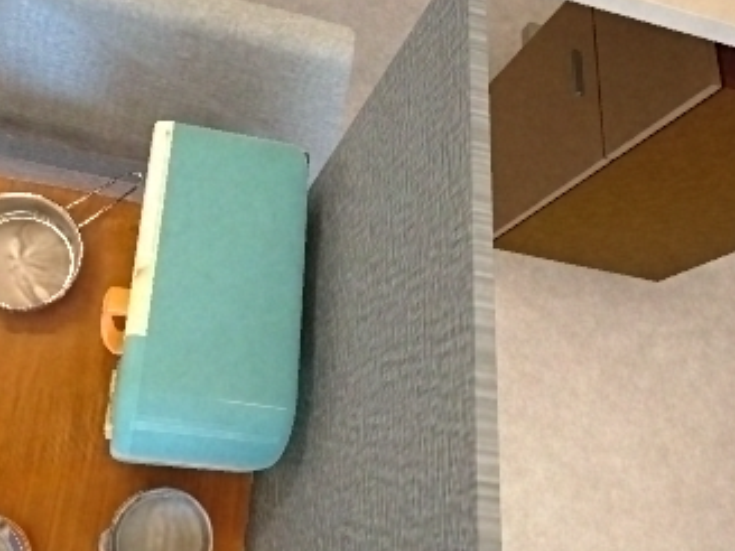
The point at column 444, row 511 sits 22cm from the camera.
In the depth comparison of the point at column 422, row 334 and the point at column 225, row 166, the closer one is the point at column 422, row 334.
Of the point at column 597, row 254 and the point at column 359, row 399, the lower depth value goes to the point at column 359, row 399.
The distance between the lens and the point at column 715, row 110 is 106cm.
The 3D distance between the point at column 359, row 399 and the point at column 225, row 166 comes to 18cm.
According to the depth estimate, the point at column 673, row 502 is 148cm from the camera.
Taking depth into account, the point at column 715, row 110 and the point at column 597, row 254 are 52cm apart.
